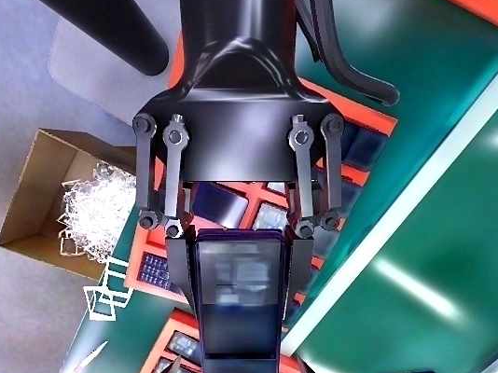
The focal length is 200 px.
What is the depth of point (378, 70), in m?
0.27
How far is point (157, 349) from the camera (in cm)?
37.2
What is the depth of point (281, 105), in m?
0.09
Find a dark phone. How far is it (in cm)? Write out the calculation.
Pixel: (248, 364)
Edge pixels: (197, 314), (282, 314)
Apparent size = 282 - 197 = 85 px
Real size ≈ 5.2 cm
Distance from the camera = focal length · real size / apparent size = 200 · 5.2 / 85 = 12.2 cm
